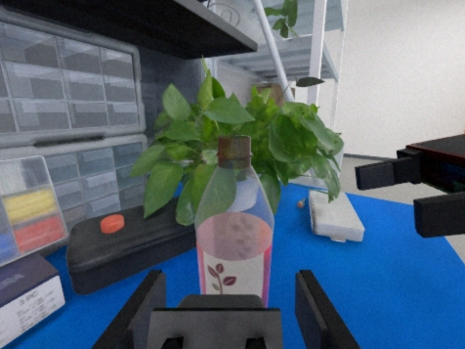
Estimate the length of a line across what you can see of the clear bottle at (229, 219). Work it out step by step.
Real span ≈ 6.2 cm
Edge pixels: (195, 216), (274, 223)
Apparent span = √((274 - 195)² + (223 - 216)²) = 79 px
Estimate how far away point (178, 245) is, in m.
0.321
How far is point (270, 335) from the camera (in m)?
0.039
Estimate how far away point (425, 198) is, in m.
0.146
